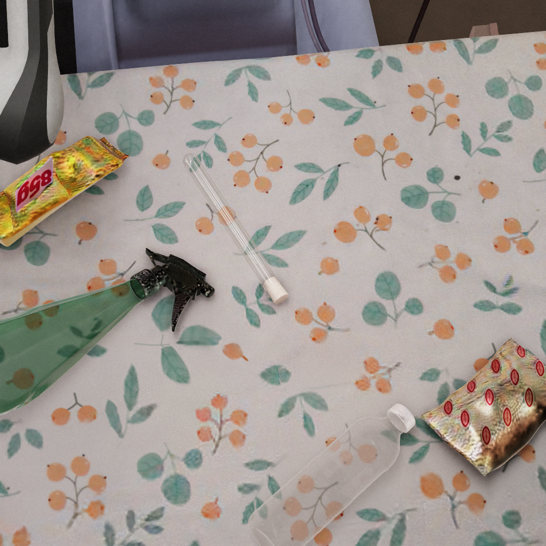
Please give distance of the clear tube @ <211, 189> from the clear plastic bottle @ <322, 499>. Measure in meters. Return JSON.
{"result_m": 0.41}
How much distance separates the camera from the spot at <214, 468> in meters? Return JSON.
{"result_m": 1.68}
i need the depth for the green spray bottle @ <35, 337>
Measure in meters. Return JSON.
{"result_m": 1.64}
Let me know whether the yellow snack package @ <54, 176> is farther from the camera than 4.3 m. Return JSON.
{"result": false}
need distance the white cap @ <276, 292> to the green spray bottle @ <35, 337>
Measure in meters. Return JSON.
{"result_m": 0.29}
